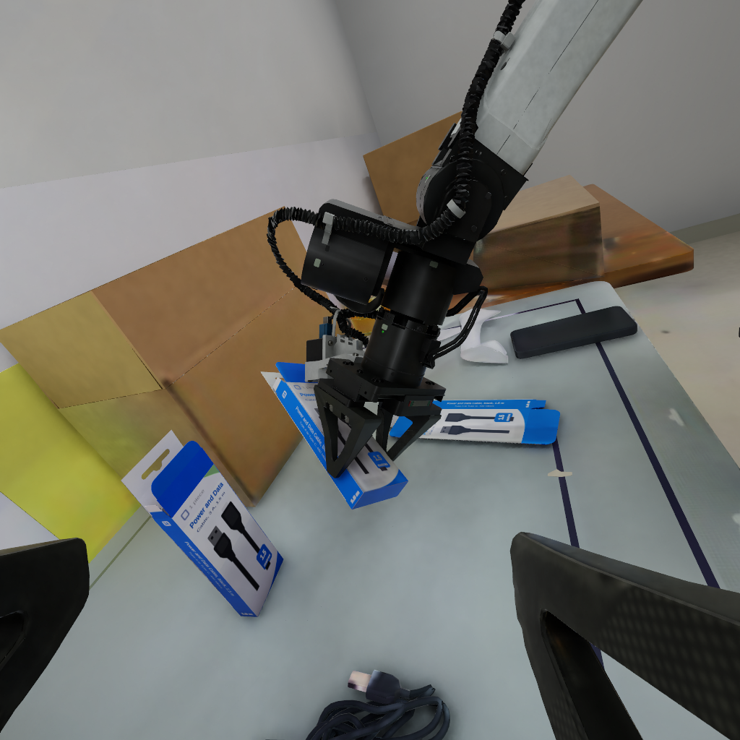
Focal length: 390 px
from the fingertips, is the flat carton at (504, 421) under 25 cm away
no
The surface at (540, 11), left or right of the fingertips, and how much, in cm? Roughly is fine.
right 12
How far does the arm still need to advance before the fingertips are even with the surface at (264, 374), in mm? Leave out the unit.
365
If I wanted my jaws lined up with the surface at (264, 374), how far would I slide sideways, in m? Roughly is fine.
left 0.11
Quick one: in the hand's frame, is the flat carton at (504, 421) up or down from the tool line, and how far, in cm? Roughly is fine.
down 8
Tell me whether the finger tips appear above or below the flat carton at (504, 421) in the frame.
below
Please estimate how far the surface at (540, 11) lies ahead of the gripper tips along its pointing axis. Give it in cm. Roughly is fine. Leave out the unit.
19
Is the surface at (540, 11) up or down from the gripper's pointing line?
up
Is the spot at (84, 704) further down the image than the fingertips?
yes
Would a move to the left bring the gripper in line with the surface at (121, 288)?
yes
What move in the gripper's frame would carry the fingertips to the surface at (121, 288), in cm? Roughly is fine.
left 26, up 8, forward 36
